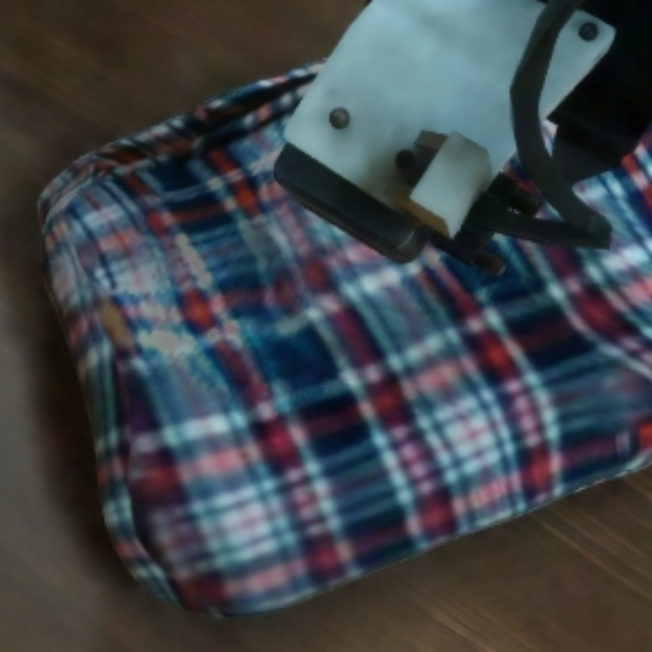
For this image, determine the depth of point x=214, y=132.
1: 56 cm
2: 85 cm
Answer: 1: 56 cm
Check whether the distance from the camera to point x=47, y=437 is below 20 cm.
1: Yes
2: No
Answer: 2: No
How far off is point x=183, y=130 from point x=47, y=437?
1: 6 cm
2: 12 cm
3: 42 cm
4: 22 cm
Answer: 2: 12 cm
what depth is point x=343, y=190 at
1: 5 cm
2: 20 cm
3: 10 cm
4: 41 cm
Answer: 4: 41 cm
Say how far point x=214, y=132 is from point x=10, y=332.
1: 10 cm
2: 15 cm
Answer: 1: 10 cm
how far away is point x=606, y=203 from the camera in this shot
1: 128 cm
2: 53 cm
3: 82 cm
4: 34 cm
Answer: 2: 53 cm
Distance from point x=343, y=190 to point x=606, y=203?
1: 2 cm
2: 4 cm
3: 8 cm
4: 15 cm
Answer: 4: 15 cm
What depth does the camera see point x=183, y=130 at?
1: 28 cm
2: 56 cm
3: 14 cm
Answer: 2: 56 cm
